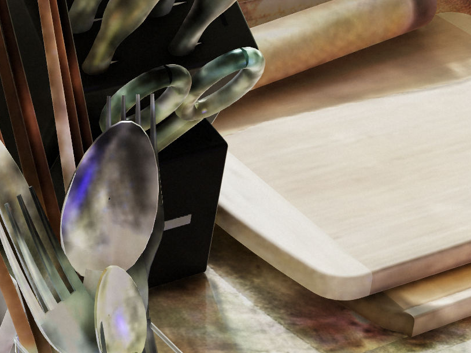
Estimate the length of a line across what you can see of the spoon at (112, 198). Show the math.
True span: about 6.8 cm
Edges: (89, 294), (131, 120)
Apparent span = sqrt((131 - 89)^2 + (294 - 120)^2) = 179 px
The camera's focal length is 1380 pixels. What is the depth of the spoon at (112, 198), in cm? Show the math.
Depth = focal length * true span / apparent span = 1380 * 6.8 / 179 = 52.4 cm
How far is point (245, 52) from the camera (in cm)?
70.4
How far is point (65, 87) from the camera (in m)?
0.554
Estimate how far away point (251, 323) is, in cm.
83.7
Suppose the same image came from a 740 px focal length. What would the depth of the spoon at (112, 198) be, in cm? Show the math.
Depth = focal length * true span / apparent span = 740 * 6.8 / 179 = 28.1 cm
